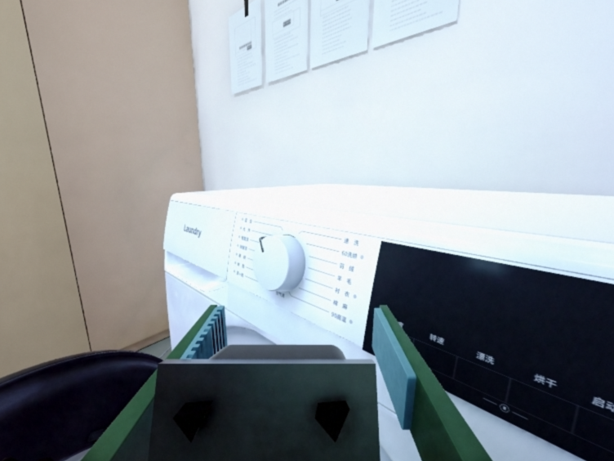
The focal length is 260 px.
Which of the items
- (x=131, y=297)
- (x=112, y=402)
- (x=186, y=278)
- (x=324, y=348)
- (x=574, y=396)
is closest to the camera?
(x=324, y=348)

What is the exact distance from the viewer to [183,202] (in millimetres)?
419

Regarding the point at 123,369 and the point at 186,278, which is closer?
the point at 123,369

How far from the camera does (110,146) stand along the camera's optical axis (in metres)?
1.117

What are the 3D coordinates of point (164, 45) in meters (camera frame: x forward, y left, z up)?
(1.215, 0.658, 0.855)

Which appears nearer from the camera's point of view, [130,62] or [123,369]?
[123,369]

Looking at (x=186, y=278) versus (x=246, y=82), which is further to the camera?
(x=246, y=82)

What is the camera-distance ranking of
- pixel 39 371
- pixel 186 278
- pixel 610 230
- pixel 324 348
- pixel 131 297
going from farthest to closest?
pixel 131 297 > pixel 186 278 > pixel 39 371 > pixel 610 230 > pixel 324 348

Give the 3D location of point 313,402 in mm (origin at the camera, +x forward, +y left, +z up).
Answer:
(31, -1, -21)

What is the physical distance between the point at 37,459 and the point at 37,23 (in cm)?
134.0

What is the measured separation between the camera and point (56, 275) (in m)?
1.045

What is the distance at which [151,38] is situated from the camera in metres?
1.172

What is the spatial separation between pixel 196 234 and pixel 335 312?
253 millimetres

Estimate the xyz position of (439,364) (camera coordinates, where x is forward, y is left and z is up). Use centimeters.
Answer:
(16.6, -8.5, -8.6)

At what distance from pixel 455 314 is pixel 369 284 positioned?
0.060 meters

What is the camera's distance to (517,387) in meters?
0.141

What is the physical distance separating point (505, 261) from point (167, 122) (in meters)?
1.473

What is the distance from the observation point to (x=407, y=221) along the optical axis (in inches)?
8.10

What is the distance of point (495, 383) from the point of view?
0.147 meters

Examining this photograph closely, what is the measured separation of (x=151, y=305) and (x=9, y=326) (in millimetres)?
477

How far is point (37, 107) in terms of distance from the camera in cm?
94.3

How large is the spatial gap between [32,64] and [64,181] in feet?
1.310

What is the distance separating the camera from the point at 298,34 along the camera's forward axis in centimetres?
87.5
